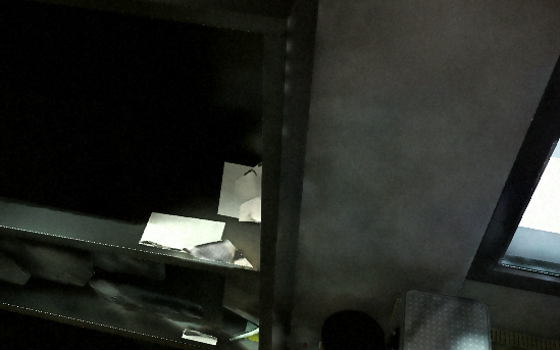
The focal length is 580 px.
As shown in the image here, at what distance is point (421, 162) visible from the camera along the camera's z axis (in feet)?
4.019

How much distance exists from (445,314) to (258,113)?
622 millimetres

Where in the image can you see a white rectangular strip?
(192, 336)

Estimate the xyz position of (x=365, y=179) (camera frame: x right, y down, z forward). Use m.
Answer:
(0.190, 0.009, 1.290)

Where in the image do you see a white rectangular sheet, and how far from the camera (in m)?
[174, 236], 1.146 m

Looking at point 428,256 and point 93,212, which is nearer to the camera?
point 93,212

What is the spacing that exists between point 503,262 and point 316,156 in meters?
0.635

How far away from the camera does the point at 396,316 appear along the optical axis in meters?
1.399

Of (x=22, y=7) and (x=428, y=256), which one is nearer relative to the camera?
(x=22, y=7)

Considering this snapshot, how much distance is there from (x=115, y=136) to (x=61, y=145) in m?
0.116

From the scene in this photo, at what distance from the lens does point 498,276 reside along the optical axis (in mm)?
1548

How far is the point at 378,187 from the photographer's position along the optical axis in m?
1.298

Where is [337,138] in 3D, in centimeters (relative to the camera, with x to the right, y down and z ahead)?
(12.1, -7.8, 122.9)

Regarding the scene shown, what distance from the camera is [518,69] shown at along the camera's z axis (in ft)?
3.394

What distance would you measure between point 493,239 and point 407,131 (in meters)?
0.469

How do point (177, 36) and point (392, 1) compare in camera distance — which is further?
point (177, 36)

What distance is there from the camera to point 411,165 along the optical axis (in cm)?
123.7

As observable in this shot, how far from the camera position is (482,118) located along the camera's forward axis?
112.0cm

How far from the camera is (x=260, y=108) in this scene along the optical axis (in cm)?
120.8
